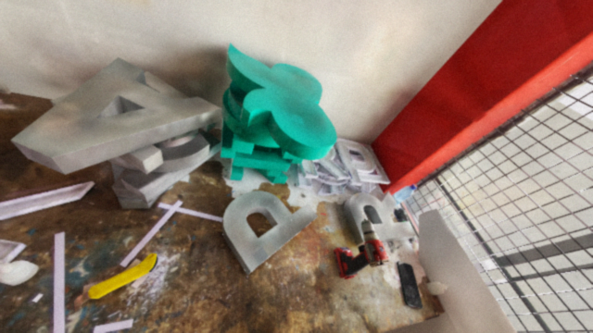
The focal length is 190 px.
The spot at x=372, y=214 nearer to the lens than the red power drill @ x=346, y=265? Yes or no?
no
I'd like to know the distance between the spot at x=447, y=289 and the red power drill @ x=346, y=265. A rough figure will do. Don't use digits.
forty-nine centimetres
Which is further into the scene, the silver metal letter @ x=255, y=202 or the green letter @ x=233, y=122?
the silver metal letter
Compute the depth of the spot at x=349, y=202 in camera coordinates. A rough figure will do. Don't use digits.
ninety centimetres
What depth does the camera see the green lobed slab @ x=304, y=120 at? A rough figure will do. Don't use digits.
fifty-five centimetres
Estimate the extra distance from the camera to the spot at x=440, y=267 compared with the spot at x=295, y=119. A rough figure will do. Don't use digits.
thirty centimetres
